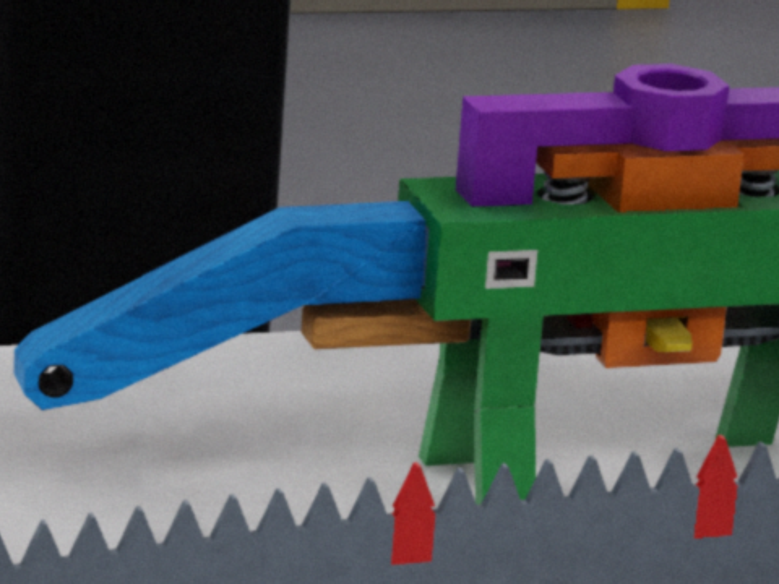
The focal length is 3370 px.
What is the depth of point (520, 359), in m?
1.047
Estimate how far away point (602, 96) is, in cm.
105.0
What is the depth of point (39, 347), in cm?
102.0
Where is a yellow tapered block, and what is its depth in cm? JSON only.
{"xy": [674, 331], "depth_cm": 106.1}
